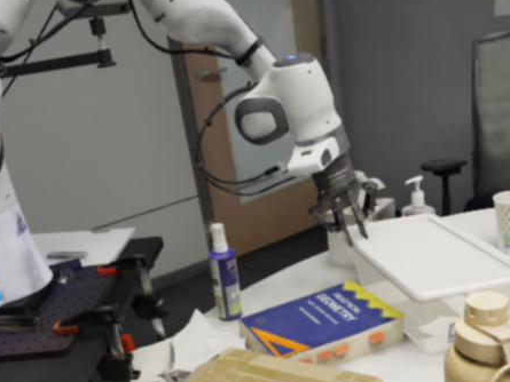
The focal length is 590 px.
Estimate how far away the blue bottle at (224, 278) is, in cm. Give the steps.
Actual size ≈ 14.2 cm
Edges: (221, 252), (230, 321)
Apparent size = √((230 − 221)² + (321 − 252)²) = 70 px
Depth = focal length × actual size ÷ apparent size = 590 × 14.2 ÷ 70 = 119.7 cm
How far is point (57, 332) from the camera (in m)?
0.888
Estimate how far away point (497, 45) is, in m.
2.037
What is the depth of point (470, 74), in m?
2.656
